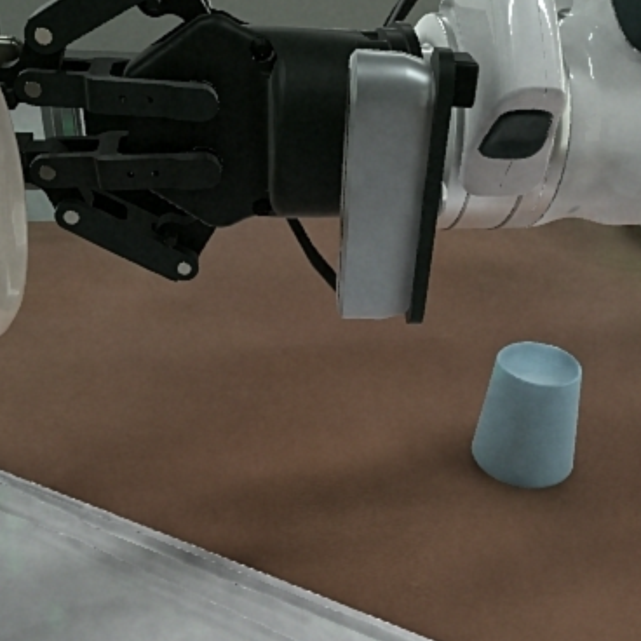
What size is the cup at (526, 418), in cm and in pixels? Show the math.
Actual size ≈ 10.2 cm
Edges: (519, 485), (534, 343)
Size in pixels = √((534 - 519)² + (485 - 343)²) = 143 px
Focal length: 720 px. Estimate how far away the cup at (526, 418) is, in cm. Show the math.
Distance = focal length × actual size / size in pixels = 720 × 10.2 / 143 = 51.4 cm
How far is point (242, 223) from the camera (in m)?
0.911
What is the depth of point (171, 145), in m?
0.275
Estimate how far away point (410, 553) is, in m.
0.444
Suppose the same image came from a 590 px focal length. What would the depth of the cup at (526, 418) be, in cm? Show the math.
Distance = focal length × actual size / size in pixels = 590 × 10.2 / 143 = 42.1 cm
